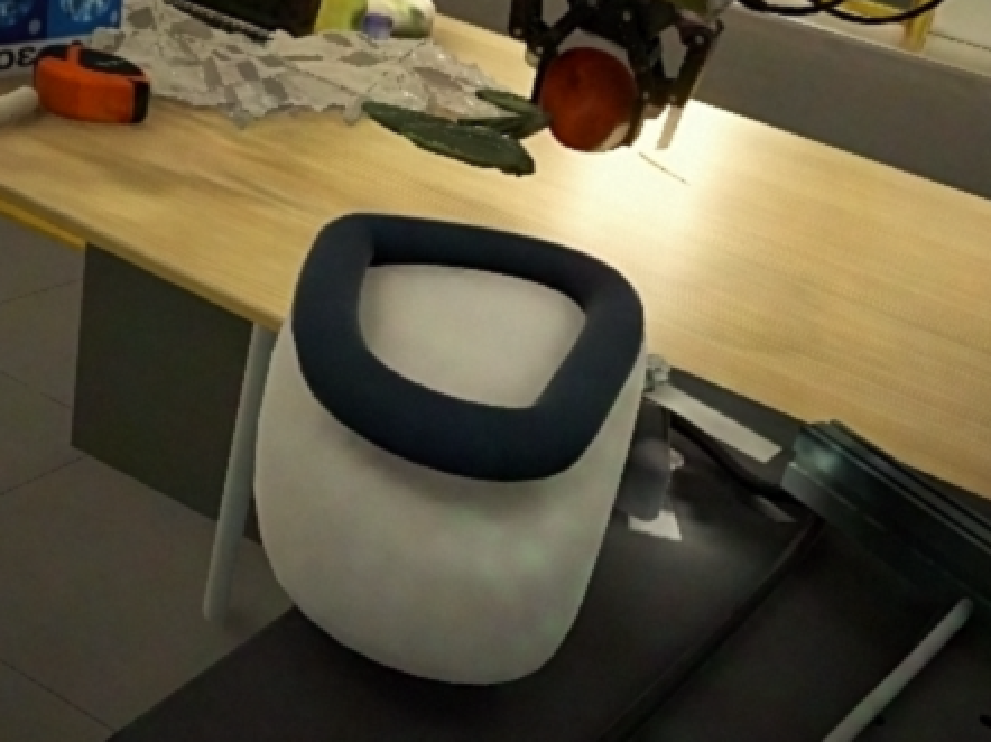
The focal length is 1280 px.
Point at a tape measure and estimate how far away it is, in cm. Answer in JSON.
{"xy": [75, 70], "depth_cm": 95.0}
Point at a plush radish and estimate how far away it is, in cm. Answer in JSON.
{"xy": [577, 84], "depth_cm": 85.2}
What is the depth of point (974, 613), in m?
0.400
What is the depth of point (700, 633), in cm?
38.9
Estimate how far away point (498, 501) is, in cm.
30.4
